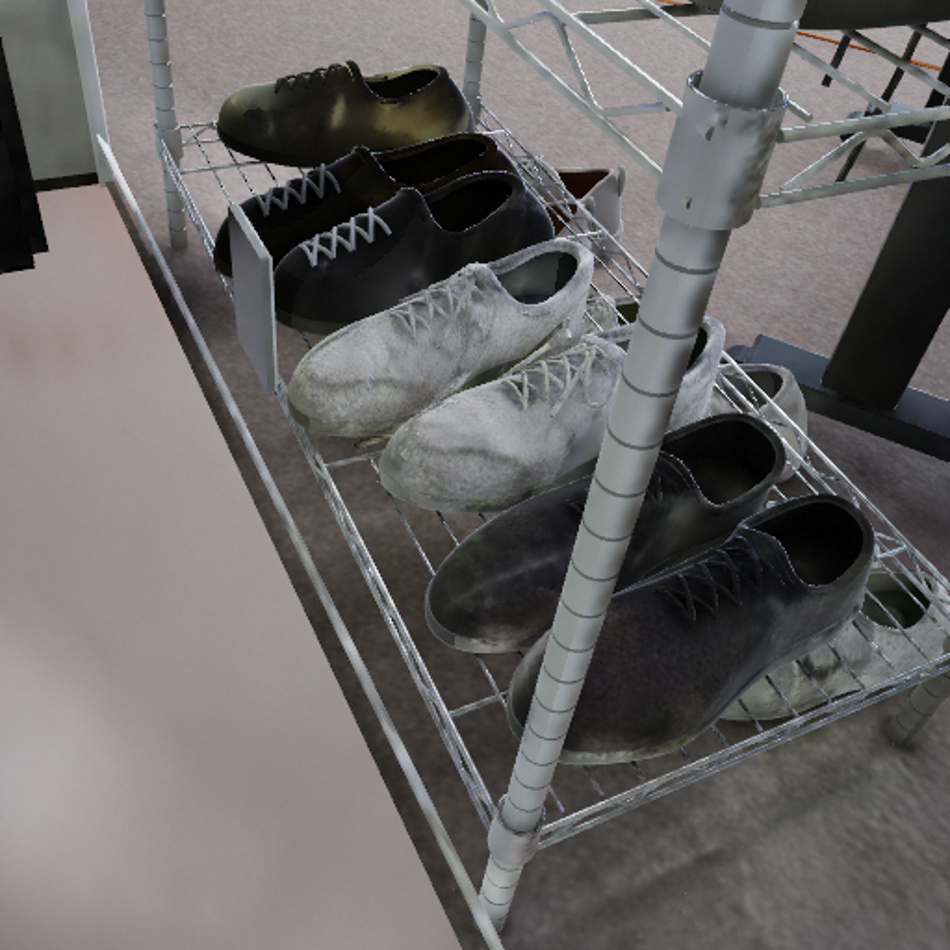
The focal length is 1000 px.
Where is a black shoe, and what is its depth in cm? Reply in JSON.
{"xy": [724, 616], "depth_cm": 62.1}
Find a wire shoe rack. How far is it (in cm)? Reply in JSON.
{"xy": [735, 164], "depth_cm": 28.4}
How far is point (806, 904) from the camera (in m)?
0.721
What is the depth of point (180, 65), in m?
1.601
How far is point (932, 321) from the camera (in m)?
0.966
